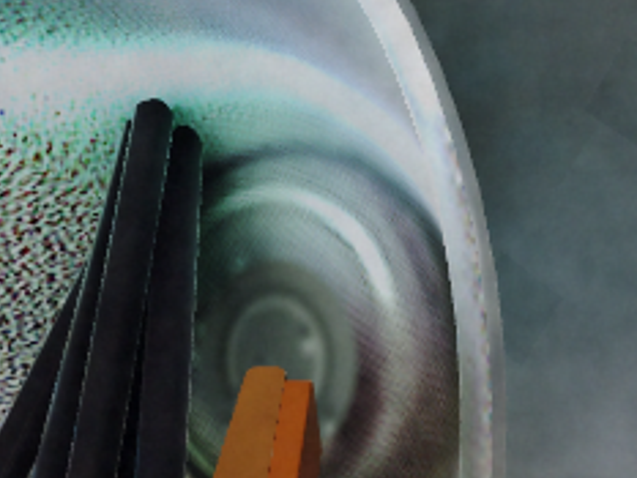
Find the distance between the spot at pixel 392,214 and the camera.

25.7 cm.

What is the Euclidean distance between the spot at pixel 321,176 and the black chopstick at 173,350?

5.2 cm.

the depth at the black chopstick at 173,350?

24.2 cm.

